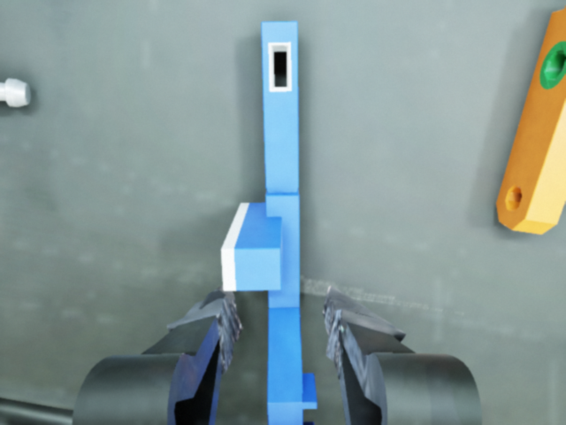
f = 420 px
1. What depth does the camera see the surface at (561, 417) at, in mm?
around 200 mm
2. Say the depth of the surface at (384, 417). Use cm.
around 8.7 cm
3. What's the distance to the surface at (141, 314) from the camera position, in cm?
around 18.7 cm
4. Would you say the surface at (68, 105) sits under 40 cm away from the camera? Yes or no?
yes
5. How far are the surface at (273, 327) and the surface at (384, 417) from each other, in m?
around 0.075 m
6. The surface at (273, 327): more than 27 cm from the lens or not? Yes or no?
no
